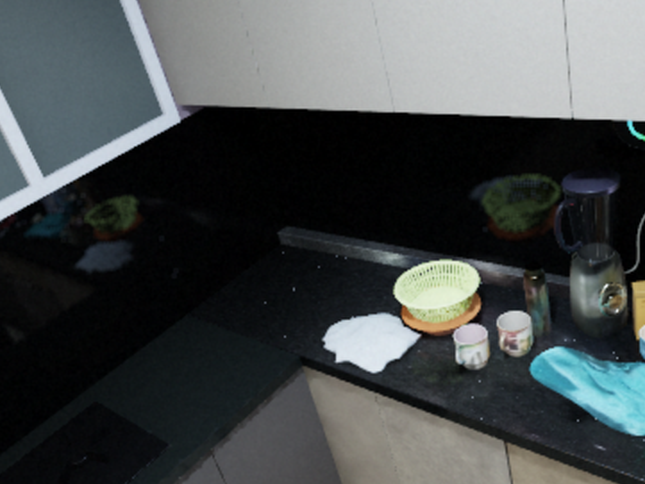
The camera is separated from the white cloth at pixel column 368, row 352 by 2.09 metres.
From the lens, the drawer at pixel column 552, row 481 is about 1.76 metres away.
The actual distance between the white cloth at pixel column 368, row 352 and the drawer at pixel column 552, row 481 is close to 0.61 metres.
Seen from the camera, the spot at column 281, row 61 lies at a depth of 2.01 metres.
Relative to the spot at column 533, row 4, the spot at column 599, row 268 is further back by 0.41 metres.
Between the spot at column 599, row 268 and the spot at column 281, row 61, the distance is 1.03 metres.
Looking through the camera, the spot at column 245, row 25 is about 2.03 metres away.
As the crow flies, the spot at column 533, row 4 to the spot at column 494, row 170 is 0.72 metres.
